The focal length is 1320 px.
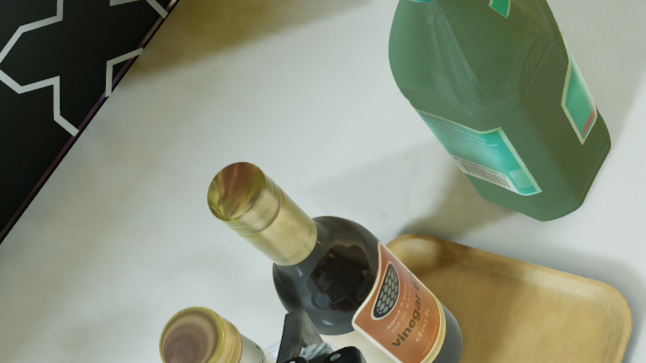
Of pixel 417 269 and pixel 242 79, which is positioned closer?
pixel 417 269

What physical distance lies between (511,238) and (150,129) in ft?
0.930

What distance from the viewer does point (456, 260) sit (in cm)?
79.2

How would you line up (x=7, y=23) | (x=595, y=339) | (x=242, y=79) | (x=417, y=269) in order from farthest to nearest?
(x=242, y=79) > (x=7, y=23) > (x=417, y=269) > (x=595, y=339)

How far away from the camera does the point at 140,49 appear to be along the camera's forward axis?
965 millimetres

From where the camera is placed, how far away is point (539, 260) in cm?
78.0

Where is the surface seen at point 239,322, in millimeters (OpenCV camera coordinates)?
(-53, 90, 844)

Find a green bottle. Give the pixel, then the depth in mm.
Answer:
[521,139], 691 mm

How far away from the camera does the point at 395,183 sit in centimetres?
83.9

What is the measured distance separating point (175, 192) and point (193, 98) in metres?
0.072

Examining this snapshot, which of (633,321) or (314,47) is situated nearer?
(633,321)

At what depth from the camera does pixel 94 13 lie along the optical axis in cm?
91.5

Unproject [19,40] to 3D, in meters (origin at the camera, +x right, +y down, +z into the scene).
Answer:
(-0.201, -0.093, 0.877)

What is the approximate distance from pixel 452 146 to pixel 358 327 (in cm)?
12.7

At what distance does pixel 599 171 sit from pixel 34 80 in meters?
0.384

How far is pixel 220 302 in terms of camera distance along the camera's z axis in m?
0.855

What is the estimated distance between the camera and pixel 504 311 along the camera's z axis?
770mm

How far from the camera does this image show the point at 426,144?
2.761 feet
